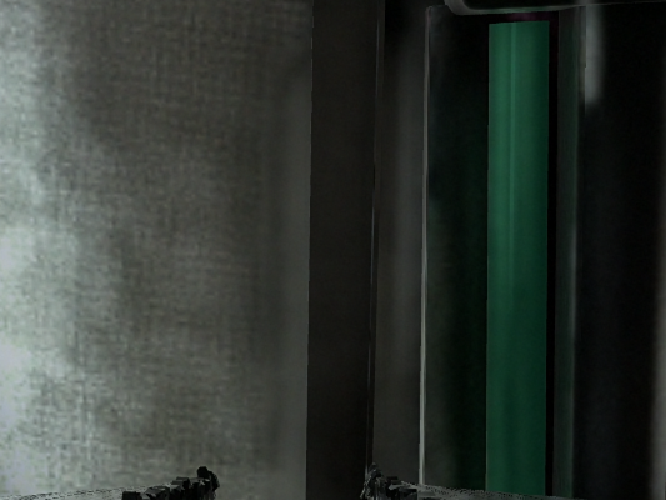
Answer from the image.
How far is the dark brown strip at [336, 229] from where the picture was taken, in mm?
About 208 mm from the camera.
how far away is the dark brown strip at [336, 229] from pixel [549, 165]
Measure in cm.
Roughly 4.1 cm in a straight line.
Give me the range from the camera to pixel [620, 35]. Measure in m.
Pixel [620, 35] sits about 0.173 m away.
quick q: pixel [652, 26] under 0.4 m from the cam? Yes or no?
Yes.
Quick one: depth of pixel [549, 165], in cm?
It's 20.0 cm away.
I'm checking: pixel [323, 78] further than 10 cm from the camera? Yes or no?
Yes.
